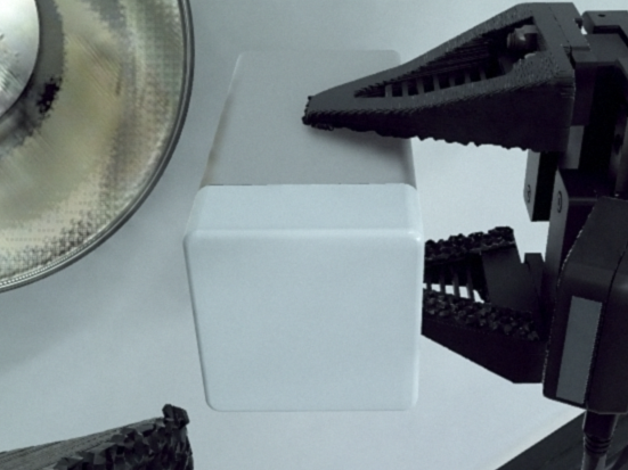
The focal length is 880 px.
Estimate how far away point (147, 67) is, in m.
0.341
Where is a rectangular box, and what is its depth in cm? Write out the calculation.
Pixel: (264, 301)
Opposite edges: (190, 299), (422, 296)
Apparent size = sqrt((422 - 190)^2 + (299 - 296)^2) = 232 px
True size: about 5.9 cm
Depth = focal length * true size / apparent size = 880 * 5.9 / 232 = 22.4 cm
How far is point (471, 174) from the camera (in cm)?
51.0
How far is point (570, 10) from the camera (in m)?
0.269
